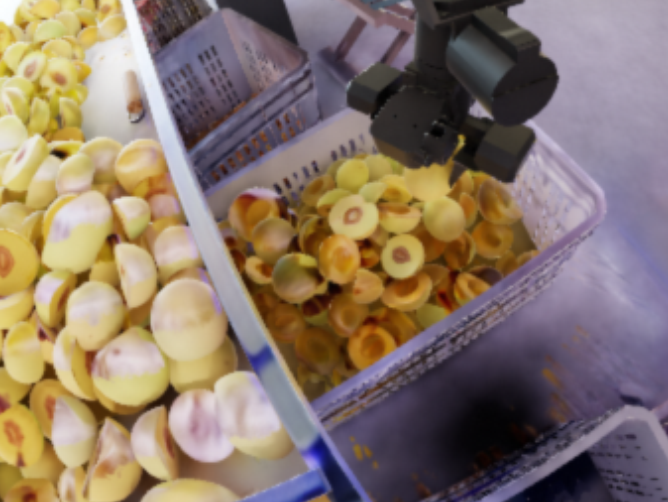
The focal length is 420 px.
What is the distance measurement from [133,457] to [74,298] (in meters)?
0.137

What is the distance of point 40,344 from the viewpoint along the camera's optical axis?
0.314m

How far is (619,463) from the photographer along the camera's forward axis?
449 mm

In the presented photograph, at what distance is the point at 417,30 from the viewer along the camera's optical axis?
297 millimetres

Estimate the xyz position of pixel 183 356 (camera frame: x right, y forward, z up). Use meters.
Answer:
(-0.120, 0.318, -0.085)

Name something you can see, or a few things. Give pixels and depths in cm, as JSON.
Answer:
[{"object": "pitted peach", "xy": [332, 256], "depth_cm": 53.6}]

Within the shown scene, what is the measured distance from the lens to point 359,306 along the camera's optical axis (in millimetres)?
554

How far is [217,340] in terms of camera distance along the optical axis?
33.0cm

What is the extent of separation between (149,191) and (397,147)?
255mm

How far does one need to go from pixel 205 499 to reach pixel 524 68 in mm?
364

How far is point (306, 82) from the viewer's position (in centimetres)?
69.6

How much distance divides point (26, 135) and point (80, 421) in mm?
401

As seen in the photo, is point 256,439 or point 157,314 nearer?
point 256,439

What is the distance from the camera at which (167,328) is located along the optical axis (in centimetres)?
31.1

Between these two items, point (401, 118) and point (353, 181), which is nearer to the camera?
point (401, 118)

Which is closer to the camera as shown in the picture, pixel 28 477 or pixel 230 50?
pixel 28 477

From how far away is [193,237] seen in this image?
372mm

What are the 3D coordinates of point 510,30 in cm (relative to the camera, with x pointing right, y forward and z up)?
(10.8, 22.1, 13.5)
